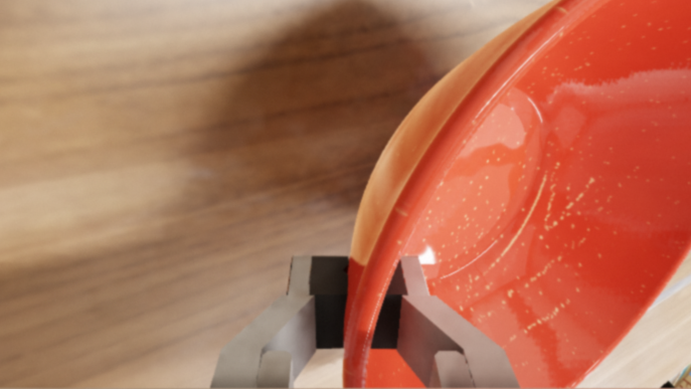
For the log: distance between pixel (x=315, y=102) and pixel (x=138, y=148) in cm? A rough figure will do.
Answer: 6
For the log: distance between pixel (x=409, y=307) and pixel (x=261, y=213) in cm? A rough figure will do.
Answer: 8
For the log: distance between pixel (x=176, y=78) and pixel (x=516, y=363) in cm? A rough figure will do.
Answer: 17
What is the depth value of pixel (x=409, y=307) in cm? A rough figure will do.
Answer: 10
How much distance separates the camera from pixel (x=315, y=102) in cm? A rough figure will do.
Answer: 15
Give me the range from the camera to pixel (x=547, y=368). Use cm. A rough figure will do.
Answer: 18
